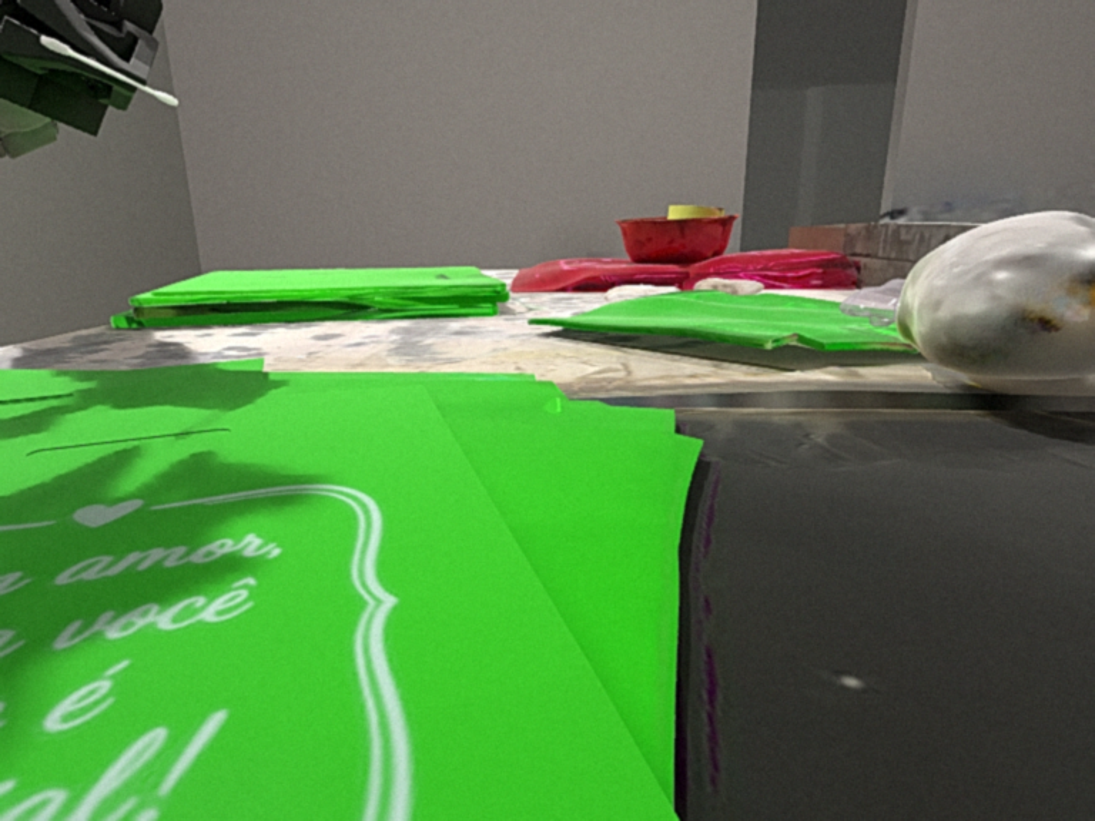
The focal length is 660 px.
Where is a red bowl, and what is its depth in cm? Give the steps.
Pixel: (705, 240)
Endpoints: (623, 241), (728, 239)
Size in pixels = √((728 - 623)² + (241 - 239)²) = 105 px
True size ≈ 18.2 cm
Depth = focal length × true size / size in pixels = 660 × 18.2 / 105 = 114.4 cm
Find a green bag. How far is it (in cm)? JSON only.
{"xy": [767, 311], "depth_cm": 63.0}
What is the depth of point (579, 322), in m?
0.597
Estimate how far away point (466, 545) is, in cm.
22.6
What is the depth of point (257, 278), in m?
0.885
